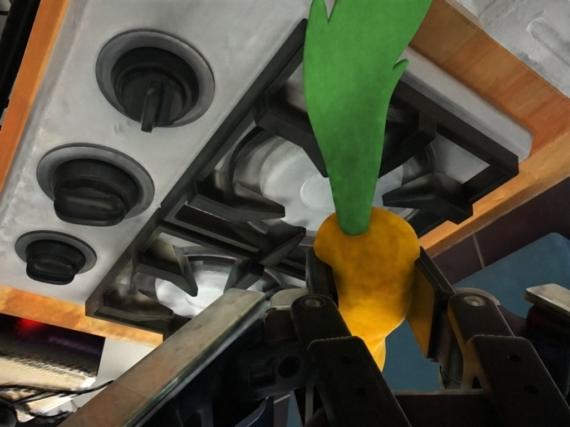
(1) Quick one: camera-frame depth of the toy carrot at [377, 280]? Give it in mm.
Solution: 146 mm
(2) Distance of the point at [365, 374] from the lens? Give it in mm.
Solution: 91 mm
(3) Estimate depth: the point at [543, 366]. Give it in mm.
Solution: 93 mm
